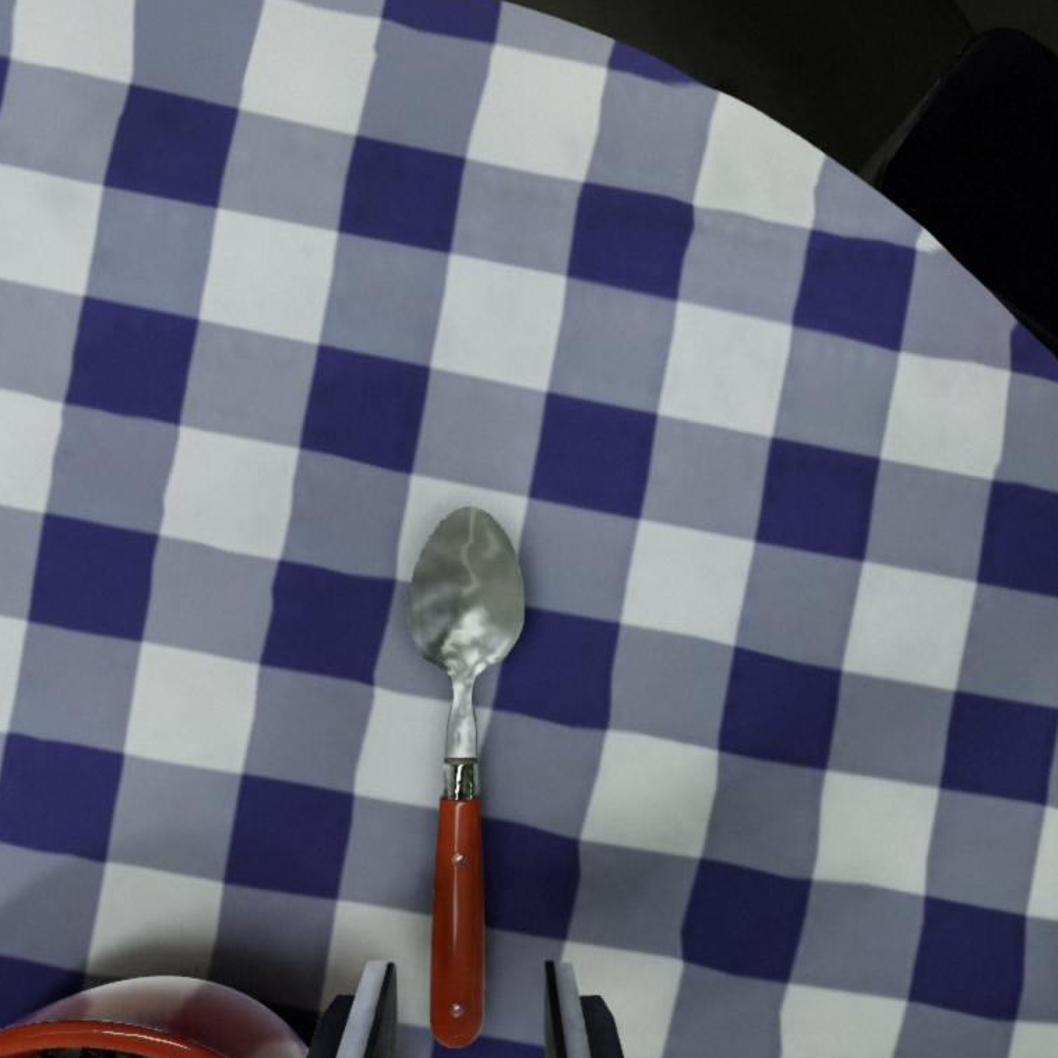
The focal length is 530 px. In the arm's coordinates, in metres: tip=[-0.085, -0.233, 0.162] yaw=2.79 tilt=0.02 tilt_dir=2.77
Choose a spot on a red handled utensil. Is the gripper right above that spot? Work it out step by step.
Red handled utensil: pixel (448, 627)
Spot straight below the gripper: (473, 836)
Offset right in the picture: about -0.009 m
Offset up in the picture: about 0.074 m
Picture right, in the arm's axes = (cos(yaw), sin(yaw)) = (cos(2.79), sin(2.79)) = (-0.939, 0.344)
Picture up, in the arm's axes = (-sin(yaw), cos(yaw)) = (-0.344, -0.939)
Move = offset right * picture right + offset up * picture up = -0.009 * (-0.939, 0.344) + 0.074 * (-0.344, -0.939) = (-0.017, -0.073) m
Goal = tip + move = (-0.085, -0.233) + (-0.017, -0.073) = (-0.102, -0.306) m
Length of the move = sqrt((-0.017)^2 + (-0.073)^2) = 0.075 m
Lined up (within 0.02 m)? 0.075 >= 0.02, so no
